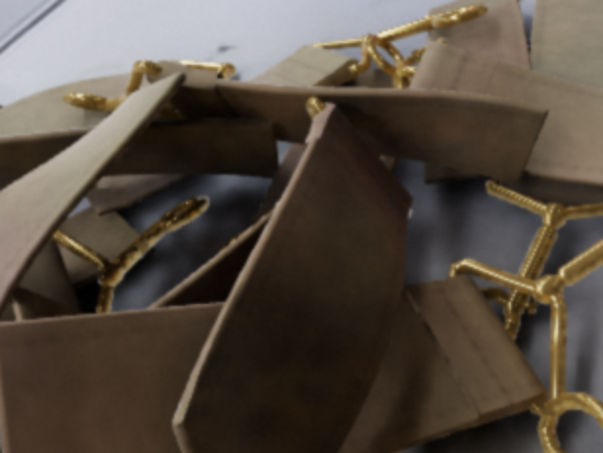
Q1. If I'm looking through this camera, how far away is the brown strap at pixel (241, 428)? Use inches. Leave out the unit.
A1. 3.9

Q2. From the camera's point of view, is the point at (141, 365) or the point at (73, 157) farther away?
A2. point at (73, 157)

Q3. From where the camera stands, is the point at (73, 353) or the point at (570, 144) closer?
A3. point at (73, 353)

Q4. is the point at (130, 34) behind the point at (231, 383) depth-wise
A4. Yes.

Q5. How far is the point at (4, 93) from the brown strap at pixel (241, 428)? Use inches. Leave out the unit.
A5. 9.7

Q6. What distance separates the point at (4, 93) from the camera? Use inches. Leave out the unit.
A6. 11.6

